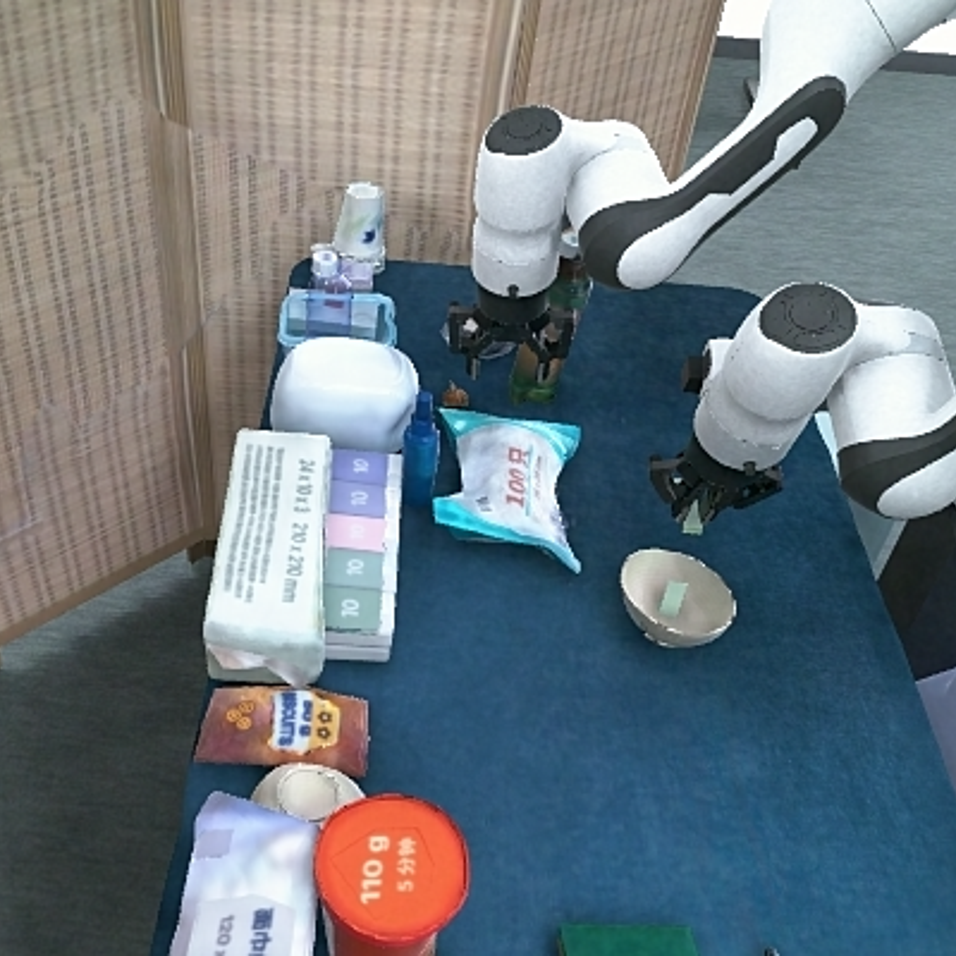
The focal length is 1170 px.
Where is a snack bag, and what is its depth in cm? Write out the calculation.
Position in the image: (249, 732)
Endpoints: (203, 719), (367, 735)
Apparent span = sqrt((367 - 203)**2 + (735 - 719)**2) = 165 px
Actual span ~ 15.3 cm
Distance = focal length * actual span / apparent span = 1170 * 15.3 / 165 = 108.5 cm
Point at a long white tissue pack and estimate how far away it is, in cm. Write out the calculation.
Position in the image: (278, 577)
Endpoints: (215, 556), (322, 559)
Apparent span = sqrt((322 - 215)**2 + (559 - 556)**2) = 107 px
Actual span ~ 10.7 cm
Distance = focal length * actual span / apparent span = 1170 * 10.7 / 107 = 117.0 cm
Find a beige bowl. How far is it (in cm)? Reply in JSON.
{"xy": [706, 622], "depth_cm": 121.0}
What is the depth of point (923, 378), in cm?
92.6
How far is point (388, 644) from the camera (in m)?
1.147
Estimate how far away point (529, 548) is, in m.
1.305
